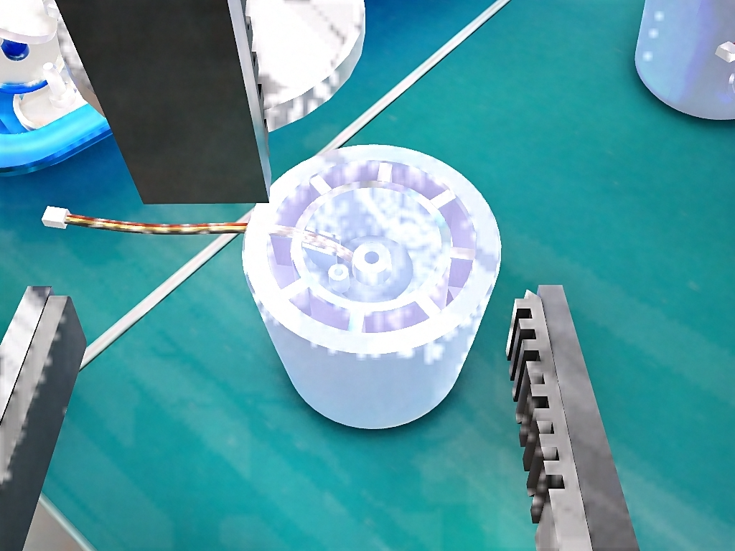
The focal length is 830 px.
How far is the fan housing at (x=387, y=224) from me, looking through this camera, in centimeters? 20.6 centimeters
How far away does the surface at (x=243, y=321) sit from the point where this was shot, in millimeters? 243 millimeters
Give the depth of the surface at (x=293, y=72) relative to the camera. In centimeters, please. 8.2 centimeters
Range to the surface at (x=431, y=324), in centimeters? 18.0 centimeters
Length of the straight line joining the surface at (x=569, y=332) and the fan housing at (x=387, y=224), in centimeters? 9.3 centimeters
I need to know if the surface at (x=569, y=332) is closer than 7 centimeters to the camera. no
